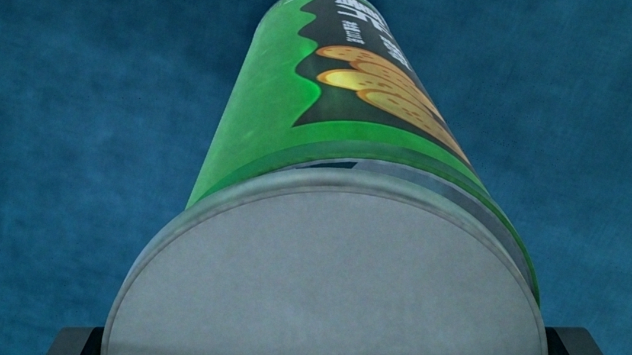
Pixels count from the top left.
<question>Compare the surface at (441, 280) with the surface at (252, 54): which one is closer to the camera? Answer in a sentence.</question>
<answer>The closer one is the surface at (441, 280).</answer>
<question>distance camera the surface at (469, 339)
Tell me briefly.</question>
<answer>Close to 9.4 cm.</answer>
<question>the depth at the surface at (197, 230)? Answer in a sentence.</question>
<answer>I'd estimate 8.6 cm.</answer>
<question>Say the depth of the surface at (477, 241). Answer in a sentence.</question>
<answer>Its depth is about 8.7 cm.</answer>
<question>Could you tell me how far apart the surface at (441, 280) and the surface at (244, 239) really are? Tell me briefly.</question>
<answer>roughly 2.9 cm</answer>
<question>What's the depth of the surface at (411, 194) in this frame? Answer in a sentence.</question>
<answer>I'd estimate 8.6 cm.</answer>
